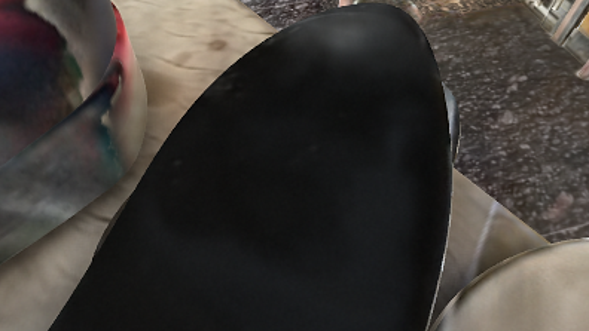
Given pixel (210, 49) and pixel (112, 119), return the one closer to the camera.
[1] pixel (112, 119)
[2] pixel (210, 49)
1
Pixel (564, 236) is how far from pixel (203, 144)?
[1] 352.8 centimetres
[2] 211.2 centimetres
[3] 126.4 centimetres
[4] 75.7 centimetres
4
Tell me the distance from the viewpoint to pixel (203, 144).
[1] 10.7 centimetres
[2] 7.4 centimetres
1
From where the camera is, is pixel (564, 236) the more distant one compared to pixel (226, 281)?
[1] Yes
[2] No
1
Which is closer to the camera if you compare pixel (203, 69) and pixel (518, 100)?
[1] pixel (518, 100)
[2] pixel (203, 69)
2
